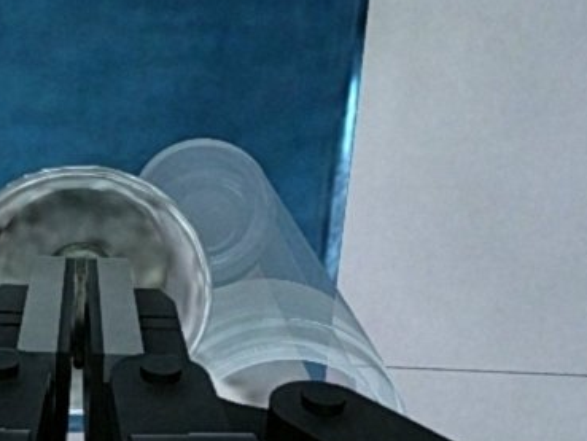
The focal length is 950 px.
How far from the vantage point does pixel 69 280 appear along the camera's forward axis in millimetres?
139

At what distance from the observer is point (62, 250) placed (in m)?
0.17

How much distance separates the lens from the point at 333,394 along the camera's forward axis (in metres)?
0.11

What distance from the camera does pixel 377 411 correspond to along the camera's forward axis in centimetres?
11.2

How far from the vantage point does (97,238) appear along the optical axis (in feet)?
0.56

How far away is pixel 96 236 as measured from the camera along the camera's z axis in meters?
0.17

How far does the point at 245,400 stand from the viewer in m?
0.31
